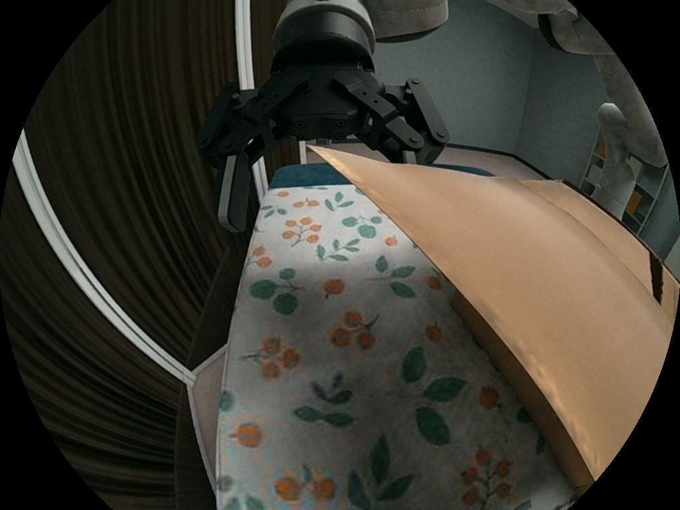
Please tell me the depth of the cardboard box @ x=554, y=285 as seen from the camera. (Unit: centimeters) Roughly 4.4 cm.
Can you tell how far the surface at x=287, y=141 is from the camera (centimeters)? Roughly 91.8 cm.
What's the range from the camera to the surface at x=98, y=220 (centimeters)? Roughly 35.8 cm.
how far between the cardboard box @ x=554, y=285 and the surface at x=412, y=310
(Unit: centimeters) Roughly 22.7 cm.
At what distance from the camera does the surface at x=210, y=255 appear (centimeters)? Roughly 71.1 cm.
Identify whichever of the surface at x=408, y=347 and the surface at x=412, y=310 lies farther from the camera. The surface at x=412, y=310.
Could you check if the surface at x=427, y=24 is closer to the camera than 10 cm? No.
